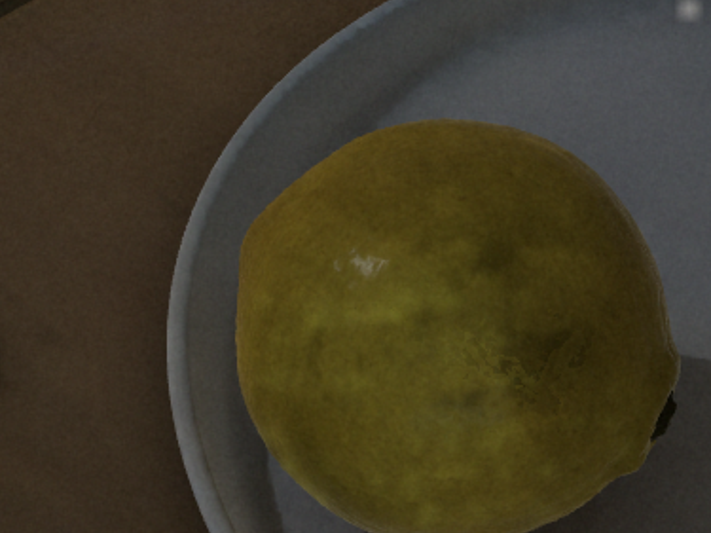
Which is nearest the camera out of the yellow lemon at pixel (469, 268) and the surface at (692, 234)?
The yellow lemon at pixel (469, 268)

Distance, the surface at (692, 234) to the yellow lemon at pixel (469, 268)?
11.2 cm

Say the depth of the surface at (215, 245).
38.1 cm

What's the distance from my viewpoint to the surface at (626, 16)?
45.8 cm

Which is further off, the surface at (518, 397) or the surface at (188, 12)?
The surface at (188, 12)

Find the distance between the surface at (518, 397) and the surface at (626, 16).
17.3 cm

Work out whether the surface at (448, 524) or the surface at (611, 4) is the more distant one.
The surface at (611, 4)

